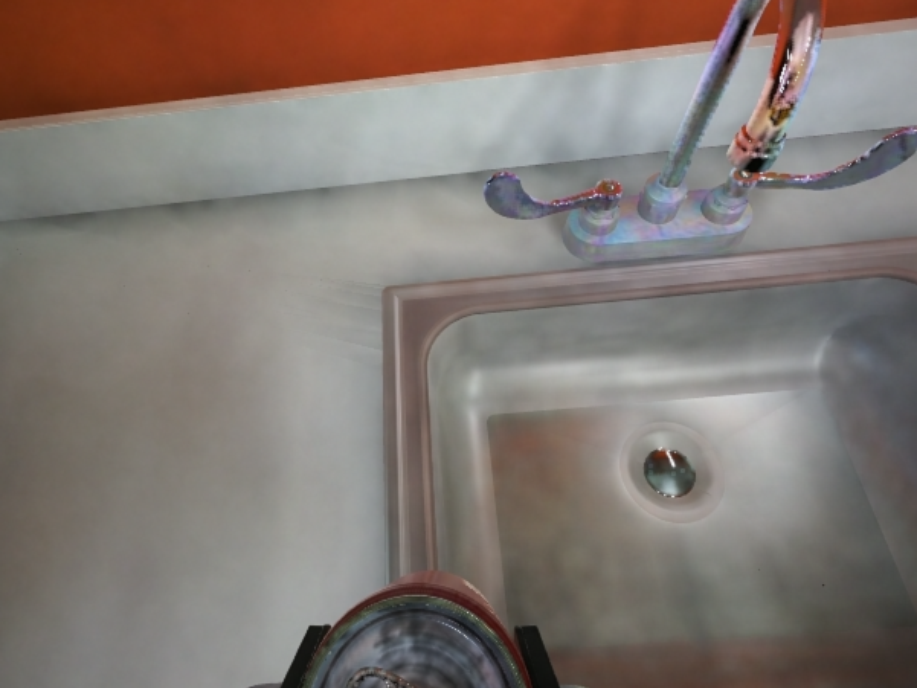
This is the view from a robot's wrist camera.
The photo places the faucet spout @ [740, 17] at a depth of 30 cm.
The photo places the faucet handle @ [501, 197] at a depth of 39 cm.
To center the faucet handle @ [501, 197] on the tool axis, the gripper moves 5 cm right and 20 cm up.
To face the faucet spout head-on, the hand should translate 17 cm right and 28 cm up.
